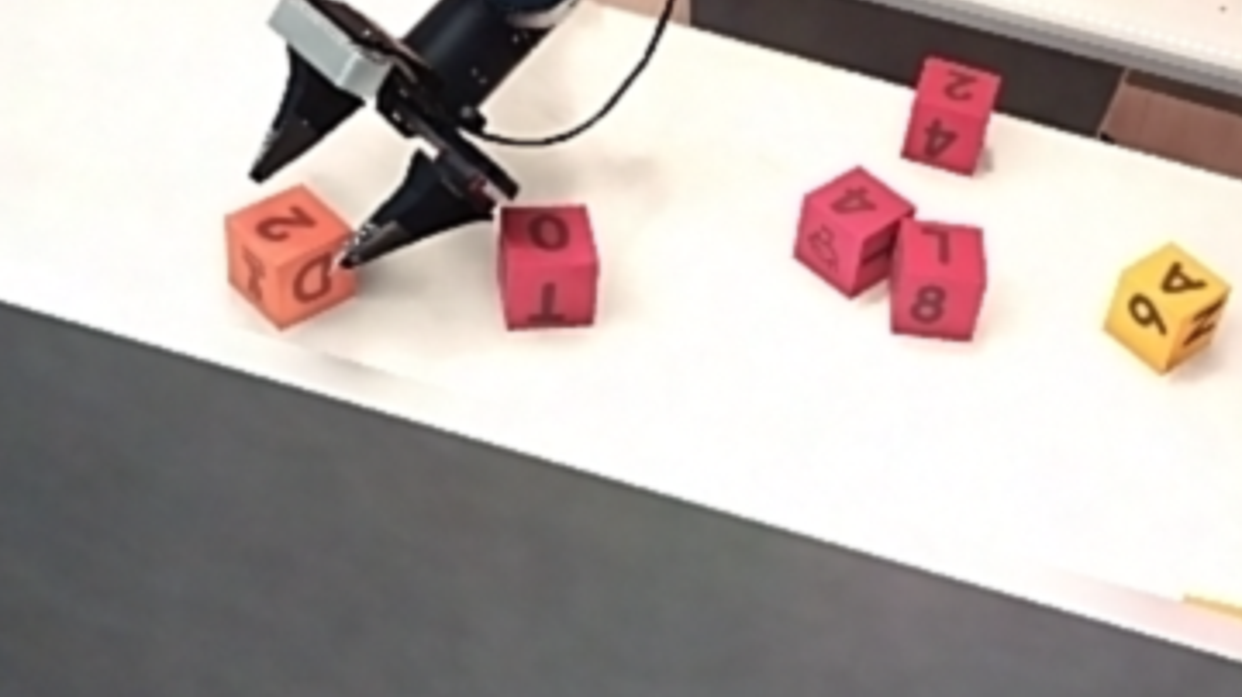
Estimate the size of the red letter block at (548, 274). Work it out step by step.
Actual size ≈ 6.8 cm
Edges: (545, 207), (551, 327)
Apparent size = sqrt((551 - 545)^2 + (327 - 207)^2) = 120 px
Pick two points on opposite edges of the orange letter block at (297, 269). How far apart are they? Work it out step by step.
Actual size ≈ 7.0 cm
Edges: (264, 197), (318, 313)
Apparent size = sqrt((318 - 264)^2 + (313 - 197)^2) = 128 px
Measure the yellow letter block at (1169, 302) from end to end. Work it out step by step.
Actual size ≈ 6.8 cm
Edges: (1131, 353), (1199, 262)
Apparent size = sqrt((1199 - 1131)^2 + (353 - 262)^2) = 114 px
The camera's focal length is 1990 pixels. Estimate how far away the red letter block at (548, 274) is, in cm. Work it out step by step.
Depth = focal length * actual size / apparent size = 1990 * 6.8 / 120 = 112.8 cm
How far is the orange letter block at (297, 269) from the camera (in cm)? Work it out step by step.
Depth = focal length * actual size / apparent size = 1990 * 7.0 / 128 = 108.8 cm
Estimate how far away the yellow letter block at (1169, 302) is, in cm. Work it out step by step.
Depth = focal length * actual size / apparent size = 1990 * 6.8 / 114 = 118.7 cm
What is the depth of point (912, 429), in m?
1.125
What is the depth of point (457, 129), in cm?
108.4
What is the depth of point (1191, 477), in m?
1.136
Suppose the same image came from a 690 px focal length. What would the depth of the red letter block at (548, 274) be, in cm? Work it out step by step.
Depth = focal length * actual size / apparent size = 690 * 6.8 / 120 = 39.1 cm
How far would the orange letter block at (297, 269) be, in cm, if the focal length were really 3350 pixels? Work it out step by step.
Depth = focal length * actual size / apparent size = 3350 * 7.0 / 128 = 183.2 cm
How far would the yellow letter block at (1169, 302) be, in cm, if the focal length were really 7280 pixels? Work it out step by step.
Depth = focal length * actual size / apparent size = 7280 * 6.8 / 114 = 434.2 cm
